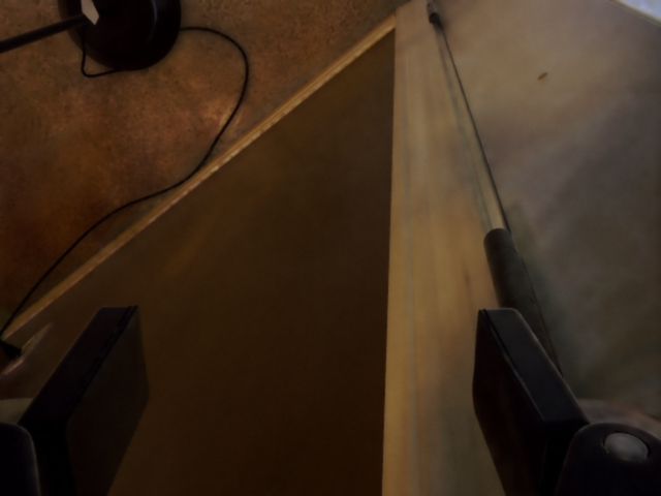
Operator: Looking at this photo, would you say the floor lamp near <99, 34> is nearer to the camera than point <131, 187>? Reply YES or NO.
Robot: YES
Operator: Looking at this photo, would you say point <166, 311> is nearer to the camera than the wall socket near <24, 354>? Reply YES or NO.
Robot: YES
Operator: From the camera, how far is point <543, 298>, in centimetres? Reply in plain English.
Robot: Point <543, 298> sits 28.2 centimetres from the camera.
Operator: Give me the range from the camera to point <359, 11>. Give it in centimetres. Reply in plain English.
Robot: From where the picture was taken, point <359, 11> is about 119.2 centimetres away.
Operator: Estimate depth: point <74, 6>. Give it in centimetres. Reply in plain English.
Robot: The depth of point <74, 6> is 118.8 centimetres.
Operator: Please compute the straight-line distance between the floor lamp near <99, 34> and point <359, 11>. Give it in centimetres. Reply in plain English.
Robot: The straight-line distance between the floor lamp near <99, 34> and point <359, 11> is 47.1 centimetres.
